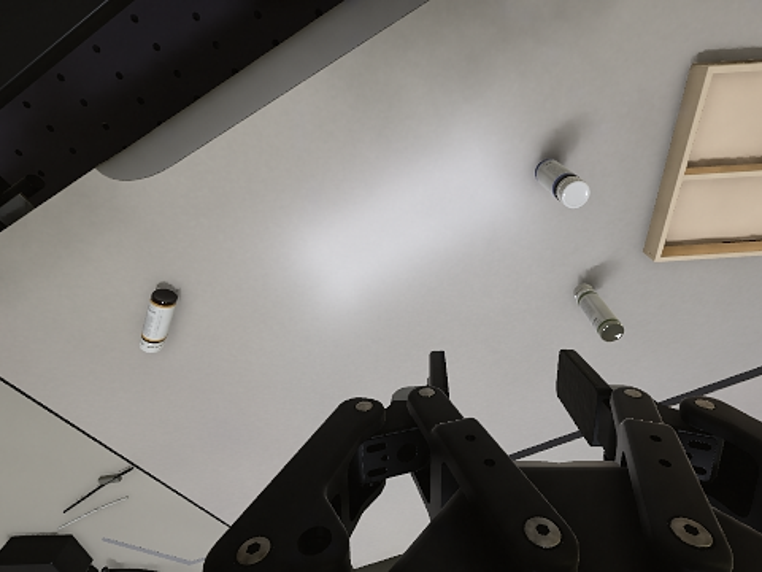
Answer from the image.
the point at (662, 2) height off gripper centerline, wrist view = up by 0.226 meters
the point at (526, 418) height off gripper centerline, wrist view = down by 0.238 meters
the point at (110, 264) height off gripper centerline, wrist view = up by 0.005 meters
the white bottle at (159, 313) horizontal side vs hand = left
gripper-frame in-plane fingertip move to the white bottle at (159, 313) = left by 0.318 meters and down by 0.047 meters
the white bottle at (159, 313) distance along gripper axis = 0.237 meters
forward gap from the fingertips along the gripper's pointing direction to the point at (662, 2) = 0.190 meters
